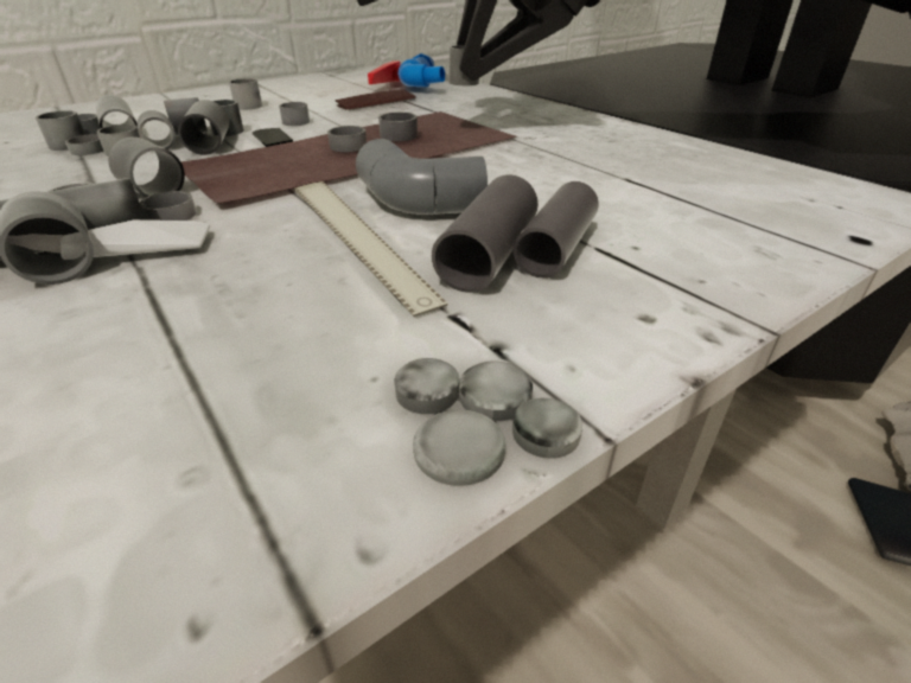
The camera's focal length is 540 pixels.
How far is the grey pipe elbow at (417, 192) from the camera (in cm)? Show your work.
Real span ≈ 2.9 cm
Edges: (414, 213), (424, 158)
Apparent span = sqrt((424 - 414)^2 + (213 - 158)^2) = 56 px
Distance = focal length * real span / apparent span = 540 * 2.9 / 56 = 28.0 cm
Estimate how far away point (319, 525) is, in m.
0.14
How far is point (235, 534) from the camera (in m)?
0.14
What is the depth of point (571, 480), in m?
0.15
